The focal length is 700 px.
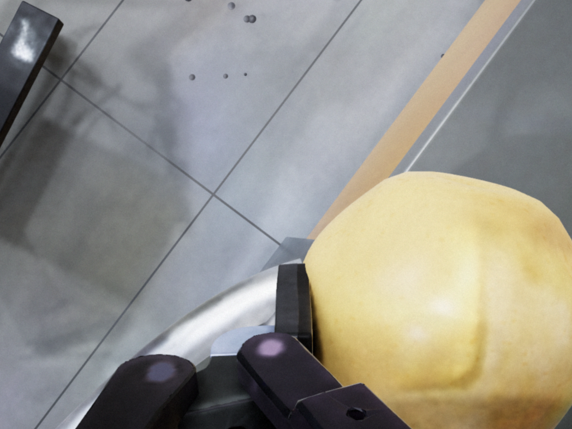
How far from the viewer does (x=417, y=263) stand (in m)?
0.137

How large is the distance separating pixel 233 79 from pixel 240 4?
0.122m

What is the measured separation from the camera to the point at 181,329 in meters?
0.331

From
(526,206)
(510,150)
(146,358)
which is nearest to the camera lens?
(146,358)

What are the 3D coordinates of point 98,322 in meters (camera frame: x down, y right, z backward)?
(0.168, -0.293, -1.097)

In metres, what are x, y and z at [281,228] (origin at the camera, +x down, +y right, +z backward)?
(0.022, -0.007, -1.111)

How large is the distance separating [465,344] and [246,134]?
0.999 meters

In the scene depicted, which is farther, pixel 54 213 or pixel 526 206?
pixel 54 213

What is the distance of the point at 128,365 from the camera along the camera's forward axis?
0.119 meters

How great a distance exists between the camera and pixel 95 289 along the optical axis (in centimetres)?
109.8

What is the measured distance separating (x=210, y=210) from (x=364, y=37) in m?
0.372

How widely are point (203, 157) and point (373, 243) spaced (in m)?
0.982

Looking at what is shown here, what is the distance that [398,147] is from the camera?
0.649 meters

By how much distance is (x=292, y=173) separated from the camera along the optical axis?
43.85 inches

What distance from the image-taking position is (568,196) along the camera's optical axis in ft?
0.847

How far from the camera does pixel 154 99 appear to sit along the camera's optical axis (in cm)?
111.1

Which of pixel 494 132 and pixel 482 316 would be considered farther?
pixel 494 132

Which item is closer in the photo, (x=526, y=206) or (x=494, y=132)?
(x=526, y=206)

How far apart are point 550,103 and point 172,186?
89.2 centimetres

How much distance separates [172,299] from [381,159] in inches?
19.57

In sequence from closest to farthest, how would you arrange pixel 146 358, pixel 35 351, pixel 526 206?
1. pixel 146 358
2. pixel 526 206
3. pixel 35 351

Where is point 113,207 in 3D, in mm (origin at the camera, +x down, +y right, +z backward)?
(-11, -271, -1103)

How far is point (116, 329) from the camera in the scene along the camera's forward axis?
1097mm
